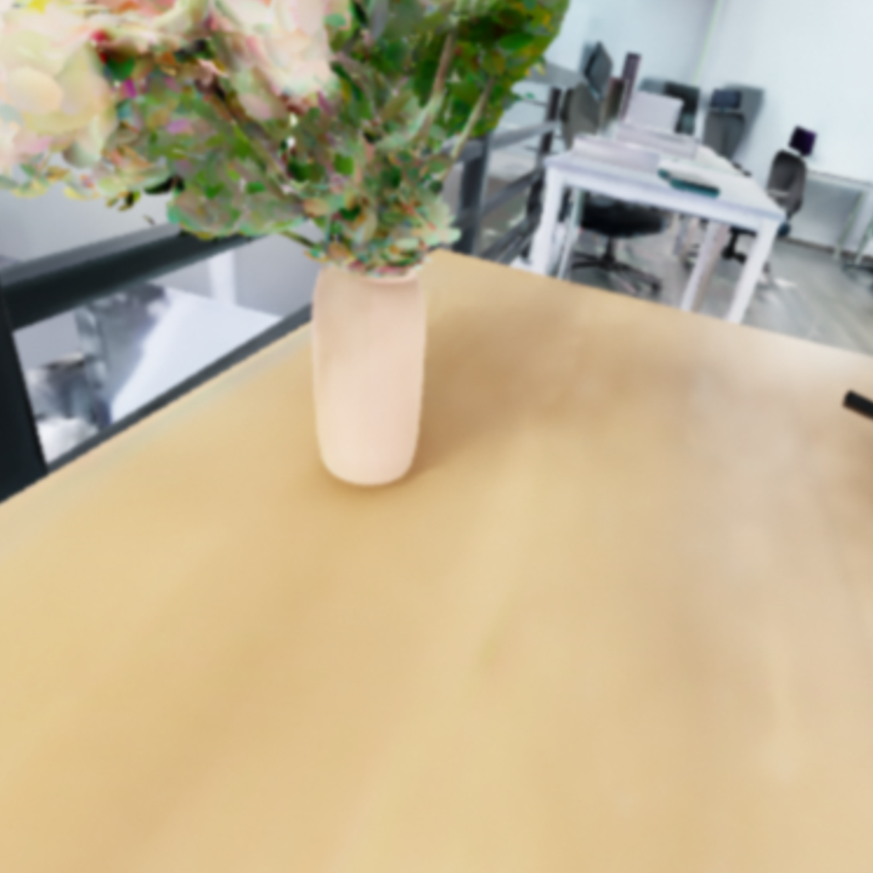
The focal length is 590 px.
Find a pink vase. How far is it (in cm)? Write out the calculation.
Pixel: (366, 347)
Edge pixels: (313, 373), (423, 373)
Apparent span = 423 - 313 = 110 px
Actual span ~ 5.6 cm
Distance = focal length * actual span / apparent span = 590 * 5.6 / 110 = 30.0 cm
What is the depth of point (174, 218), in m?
0.21
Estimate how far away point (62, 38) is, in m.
0.13
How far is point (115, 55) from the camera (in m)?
0.15
